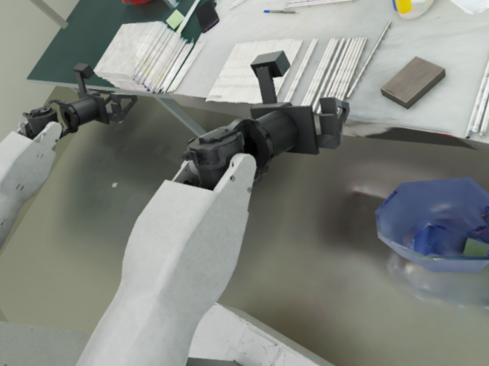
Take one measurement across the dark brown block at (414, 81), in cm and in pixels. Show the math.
Real span ≈ 7.4 cm
Edge pixels: (402, 68), (425, 94)
Span in the image = √((425 - 402)² + (94 - 68)²) = 35 px
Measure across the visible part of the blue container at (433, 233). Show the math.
Real span ≈ 29.9 cm
Edge pixels: (433, 179), (433, 271)
Span in the image = 271 - 179 = 92 px
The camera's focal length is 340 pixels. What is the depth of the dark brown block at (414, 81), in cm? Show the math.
Distance from the camera = focal length × real span / span in the image = 340 × 7.4 / 35 = 71.9 cm
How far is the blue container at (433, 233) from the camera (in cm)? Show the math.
Distance from the camera = focal length × real span / span in the image = 340 × 29.9 / 92 = 110.5 cm
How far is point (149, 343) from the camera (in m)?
0.32
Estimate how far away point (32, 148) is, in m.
0.70
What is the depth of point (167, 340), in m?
0.32
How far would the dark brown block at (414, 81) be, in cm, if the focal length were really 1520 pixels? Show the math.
Distance from the camera = focal length × real span / span in the image = 1520 × 7.4 / 35 = 321.4 cm
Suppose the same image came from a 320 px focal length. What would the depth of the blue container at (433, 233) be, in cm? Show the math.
Distance from the camera = focal length × real span / span in the image = 320 × 29.9 / 92 = 104.0 cm
